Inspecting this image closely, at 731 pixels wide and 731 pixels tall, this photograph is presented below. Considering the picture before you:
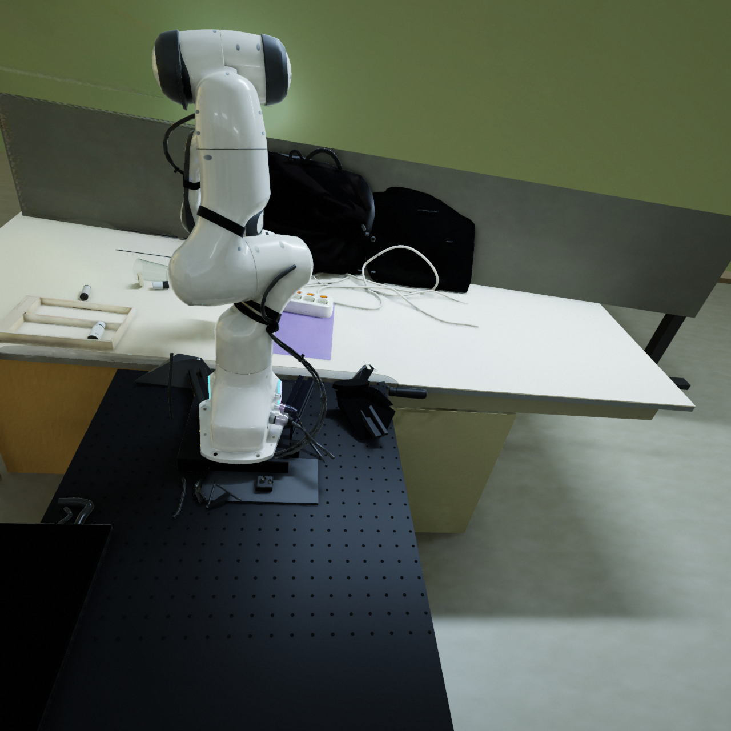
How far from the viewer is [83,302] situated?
138.2cm

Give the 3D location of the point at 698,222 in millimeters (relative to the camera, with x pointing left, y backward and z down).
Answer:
(-1184, -1772, -509)

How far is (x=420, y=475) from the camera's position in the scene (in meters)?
1.63

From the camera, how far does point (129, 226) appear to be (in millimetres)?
1825

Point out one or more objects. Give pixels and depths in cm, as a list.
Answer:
- light wooden divided tray (63, 319): 131.3 cm
- clear container (145, 270): 152.6 cm

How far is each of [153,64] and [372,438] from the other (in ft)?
2.62

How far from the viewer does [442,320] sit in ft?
5.41

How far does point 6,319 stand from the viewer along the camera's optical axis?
4.155 feet

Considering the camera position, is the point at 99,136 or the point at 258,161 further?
the point at 99,136

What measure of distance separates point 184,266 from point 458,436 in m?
1.02

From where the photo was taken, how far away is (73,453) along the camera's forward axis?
5.702 feet

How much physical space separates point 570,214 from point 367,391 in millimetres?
1115

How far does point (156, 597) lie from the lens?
2.511ft

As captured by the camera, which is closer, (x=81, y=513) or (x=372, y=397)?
(x=81, y=513)

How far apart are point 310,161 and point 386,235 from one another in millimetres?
357

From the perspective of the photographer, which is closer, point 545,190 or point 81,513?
point 81,513

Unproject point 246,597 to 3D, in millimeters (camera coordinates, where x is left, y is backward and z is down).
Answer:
(188, -786, 367)

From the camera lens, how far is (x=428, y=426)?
1.50 metres
